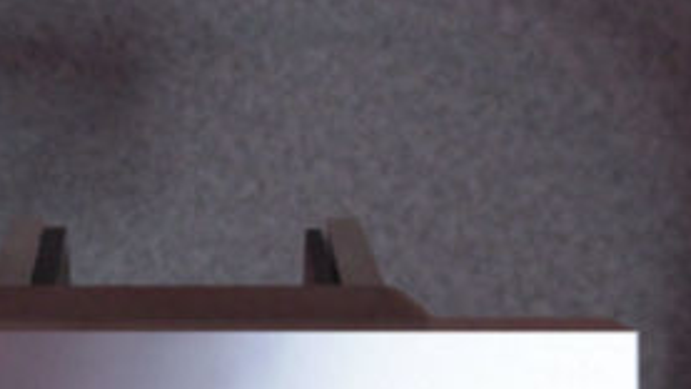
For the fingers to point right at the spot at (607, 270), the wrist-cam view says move down.
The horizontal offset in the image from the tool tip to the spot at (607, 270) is 10 cm right.
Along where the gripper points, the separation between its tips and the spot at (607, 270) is 9 cm.
